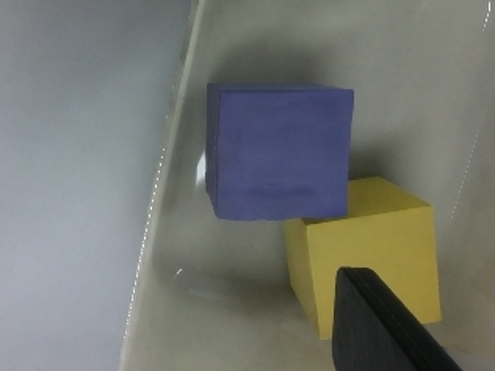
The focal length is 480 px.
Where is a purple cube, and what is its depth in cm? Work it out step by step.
Location: (301, 157)
Edges: (279, 82), (279, 220)
Apparent span = 220 - 82 = 138 px
Actual span: about 6.7 cm
Depth = focal length * actual span / apparent span = 480 * 6.7 / 138 = 23.3 cm
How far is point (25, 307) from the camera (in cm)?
29.7
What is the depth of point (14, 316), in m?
0.298
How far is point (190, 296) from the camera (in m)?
0.283
